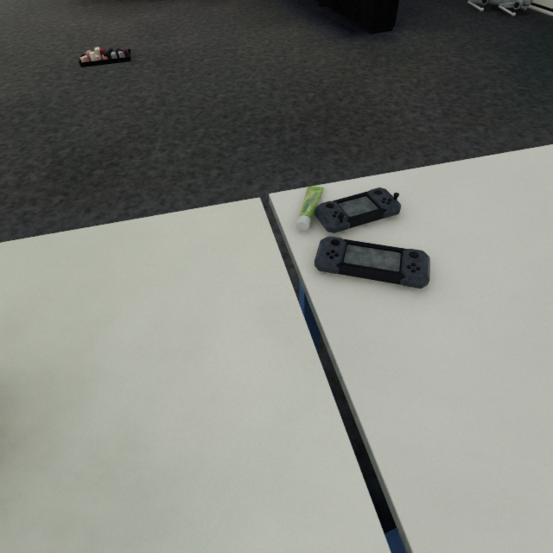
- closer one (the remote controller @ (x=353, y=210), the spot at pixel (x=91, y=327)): the spot at pixel (x=91, y=327)
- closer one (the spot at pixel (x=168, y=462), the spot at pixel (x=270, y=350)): the spot at pixel (x=168, y=462)
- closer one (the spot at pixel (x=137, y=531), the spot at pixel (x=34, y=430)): the spot at pixel (x=137, y=531)
